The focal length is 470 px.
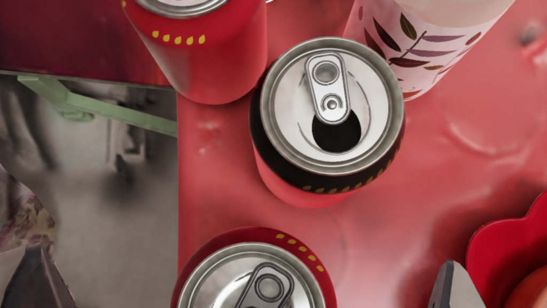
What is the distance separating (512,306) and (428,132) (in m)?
0.111

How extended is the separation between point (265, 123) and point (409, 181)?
5.68 inches

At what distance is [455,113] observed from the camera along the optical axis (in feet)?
0.988

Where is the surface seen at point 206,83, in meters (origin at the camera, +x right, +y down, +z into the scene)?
(-0.036, -0.038, 0.253)

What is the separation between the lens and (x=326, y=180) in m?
0.188

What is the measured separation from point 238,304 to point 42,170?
27.84 inches

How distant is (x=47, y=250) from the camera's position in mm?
703

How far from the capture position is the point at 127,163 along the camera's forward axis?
2.541 ft

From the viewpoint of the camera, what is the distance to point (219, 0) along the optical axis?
19.6 cm

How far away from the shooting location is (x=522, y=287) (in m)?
0.268

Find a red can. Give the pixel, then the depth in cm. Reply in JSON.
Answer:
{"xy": [304, 156], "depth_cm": 18.4}

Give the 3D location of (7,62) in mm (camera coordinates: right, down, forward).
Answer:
(-315, -108, 552)

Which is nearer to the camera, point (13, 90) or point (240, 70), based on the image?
point (240, 70)

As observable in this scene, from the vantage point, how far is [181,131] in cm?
30.2

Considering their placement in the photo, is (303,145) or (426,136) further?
(426,136)

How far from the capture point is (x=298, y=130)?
18.5cm

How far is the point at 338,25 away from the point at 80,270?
2.025ft
